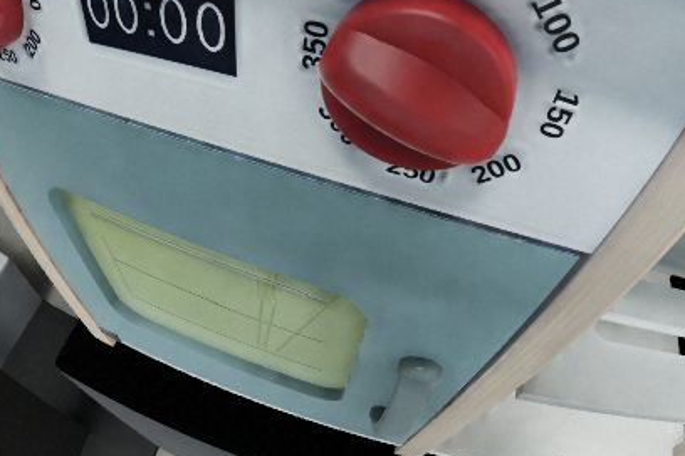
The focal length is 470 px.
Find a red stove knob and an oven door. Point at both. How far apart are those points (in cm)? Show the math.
Red stove knob: pixel (398, 94), depth ≈ 7.8 cm
Oven door: pixel (203, 284), depth ≈ 20.8 cm
Difference in the image plane ≈ 10.7 cm
Depth difference = 20.8 - 7.8 = 13.0 cm
Straight-line distance = sqrt(difference in the image plane^2 + depth difference^2) = sqrt(10.7^2 + 13.0^2) = 16.8 cm
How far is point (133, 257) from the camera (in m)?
0.214
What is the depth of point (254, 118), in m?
0.113
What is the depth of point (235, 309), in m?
0.217
